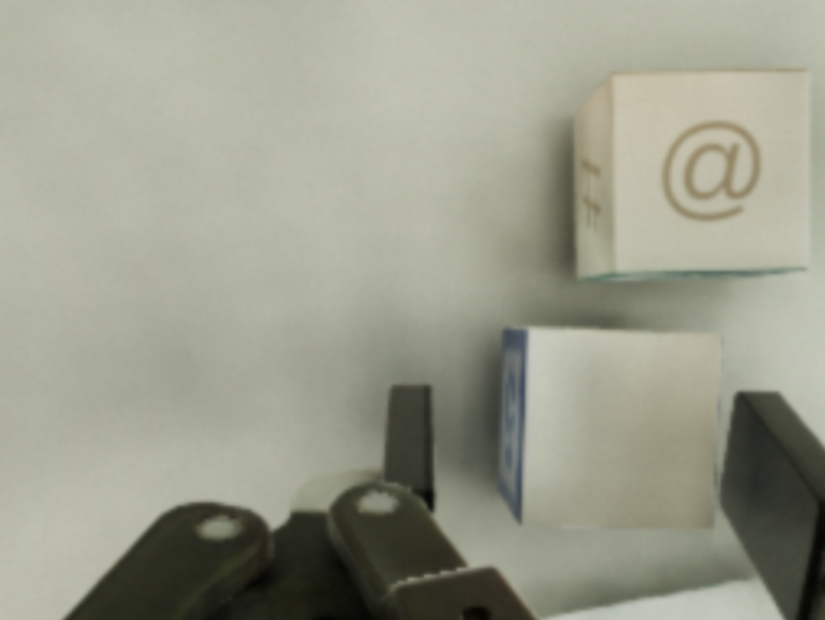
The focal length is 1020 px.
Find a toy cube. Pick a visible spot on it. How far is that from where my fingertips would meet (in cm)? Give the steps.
Where the fingertips would meet: at (574, 436), depth ≈ 17.3 cm
Toy cube: at (559, 425), depth ≈ 15.4 cm
Ahead = object depth − fingertip depth = 15.4 − 17.3 = -1.9 cm
Right of the fingertips ≈ -0.5 cm
Down from the fingertips ≈ -0.3 cm
Straight-line distance = √(ahead² + right² + down²) = √((-1.9)² + (-0.5)² + (-0.3)²) = 2.0 cm
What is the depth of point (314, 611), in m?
0.119
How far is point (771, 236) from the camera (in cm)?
15.3
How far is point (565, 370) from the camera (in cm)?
15.3
